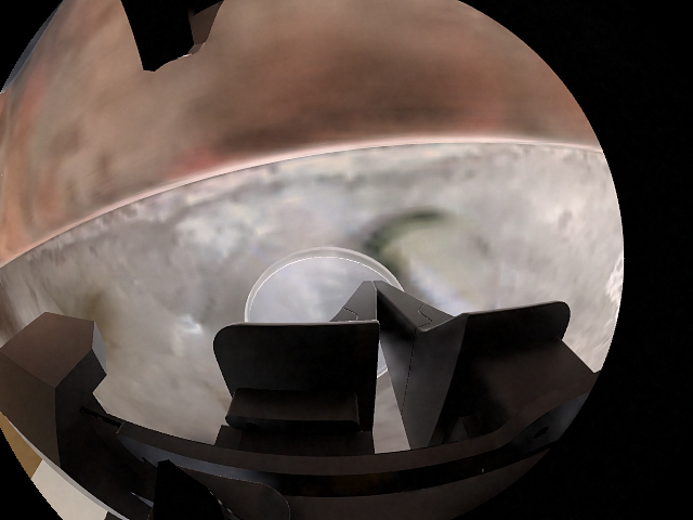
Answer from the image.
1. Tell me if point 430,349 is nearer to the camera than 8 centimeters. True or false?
true
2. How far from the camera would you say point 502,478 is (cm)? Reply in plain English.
The scene depth at point 502,478 is 1.5 centimeters.
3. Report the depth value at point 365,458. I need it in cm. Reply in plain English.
In camera coordinates, point 365,458 has a depth of 2.9 centimeters.
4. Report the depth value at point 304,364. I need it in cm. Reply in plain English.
In camera coordinates, point 304,364 has a depth of 4.2 centimeters.
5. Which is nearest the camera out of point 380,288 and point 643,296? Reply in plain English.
Between point 380,288 and point 643,296, the one closer to the camera is point 643,296.
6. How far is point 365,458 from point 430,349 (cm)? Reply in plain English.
From point 365,458 to point 430,349 it is 3.2 centimeters.
